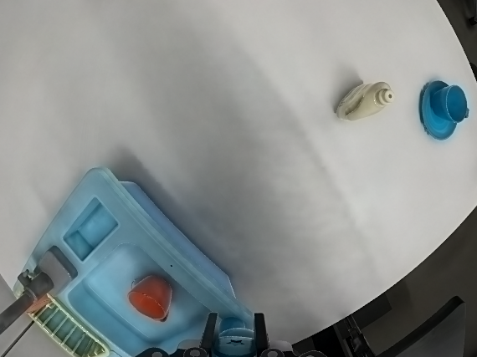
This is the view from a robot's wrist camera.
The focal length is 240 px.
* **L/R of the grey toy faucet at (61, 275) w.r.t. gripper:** left
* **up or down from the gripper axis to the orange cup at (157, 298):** down
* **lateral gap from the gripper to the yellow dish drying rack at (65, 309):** 0.264 m to the left
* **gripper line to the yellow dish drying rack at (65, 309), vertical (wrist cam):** 0.116 m down
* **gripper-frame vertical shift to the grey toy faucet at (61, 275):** 0.037 m down
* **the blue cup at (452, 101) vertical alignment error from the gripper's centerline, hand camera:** 0.206 m up
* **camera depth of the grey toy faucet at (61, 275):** 0.212 m
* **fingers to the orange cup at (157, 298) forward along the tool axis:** 0.119 m
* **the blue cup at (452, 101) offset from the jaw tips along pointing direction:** 0.144 m
